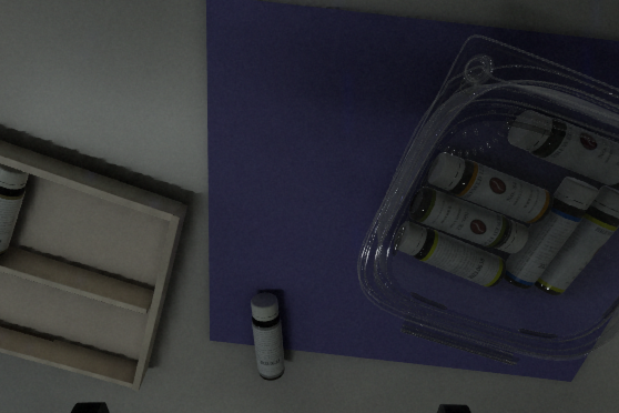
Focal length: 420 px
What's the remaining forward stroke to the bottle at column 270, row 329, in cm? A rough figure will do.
16
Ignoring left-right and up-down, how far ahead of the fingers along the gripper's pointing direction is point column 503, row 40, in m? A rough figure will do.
0.19
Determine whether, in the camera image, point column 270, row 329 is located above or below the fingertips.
above
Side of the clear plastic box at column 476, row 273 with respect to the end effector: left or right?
right
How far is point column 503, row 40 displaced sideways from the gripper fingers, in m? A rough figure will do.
right: 0.13
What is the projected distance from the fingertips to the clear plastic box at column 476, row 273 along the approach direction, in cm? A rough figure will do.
12
